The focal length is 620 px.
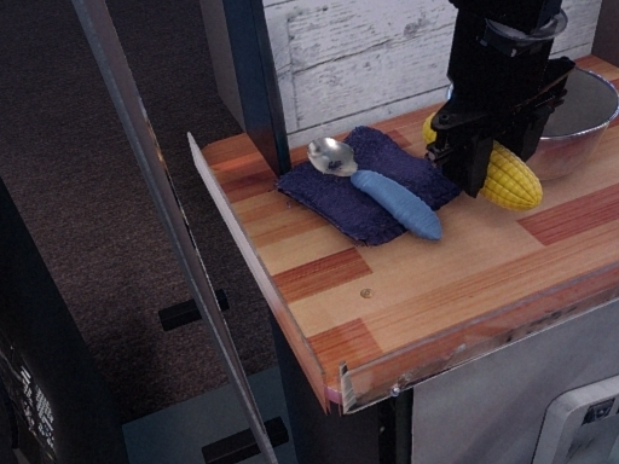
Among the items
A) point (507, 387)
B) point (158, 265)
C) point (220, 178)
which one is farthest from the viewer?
point (158, 265)

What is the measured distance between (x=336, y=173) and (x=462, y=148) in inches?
5.03

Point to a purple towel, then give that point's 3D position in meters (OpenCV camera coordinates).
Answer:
(324, 199), at (0.011, -0.023, 0.445)

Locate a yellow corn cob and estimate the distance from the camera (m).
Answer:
(513, 189), 0.366 m

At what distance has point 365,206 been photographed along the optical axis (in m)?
0.438

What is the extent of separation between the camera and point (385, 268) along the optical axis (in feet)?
1.302

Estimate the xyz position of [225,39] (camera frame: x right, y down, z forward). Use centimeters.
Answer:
(-18.6, -42.6, 137.4)

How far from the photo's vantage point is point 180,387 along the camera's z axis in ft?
3.228

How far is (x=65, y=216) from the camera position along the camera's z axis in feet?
4.516

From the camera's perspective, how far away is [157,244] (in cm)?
127.0

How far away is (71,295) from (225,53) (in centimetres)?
64.3

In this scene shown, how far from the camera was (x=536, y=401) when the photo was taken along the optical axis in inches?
16.92

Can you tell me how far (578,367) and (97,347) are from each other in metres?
0.859

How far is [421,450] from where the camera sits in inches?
16.81

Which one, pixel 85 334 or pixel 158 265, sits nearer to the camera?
pixel 85 334

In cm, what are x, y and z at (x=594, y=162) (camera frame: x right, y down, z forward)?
(20.8, -5.1, 46.3)

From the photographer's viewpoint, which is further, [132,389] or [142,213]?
[142,213]

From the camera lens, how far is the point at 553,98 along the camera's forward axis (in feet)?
1.199

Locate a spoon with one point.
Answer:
(428, 230)

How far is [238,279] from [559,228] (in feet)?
2.681
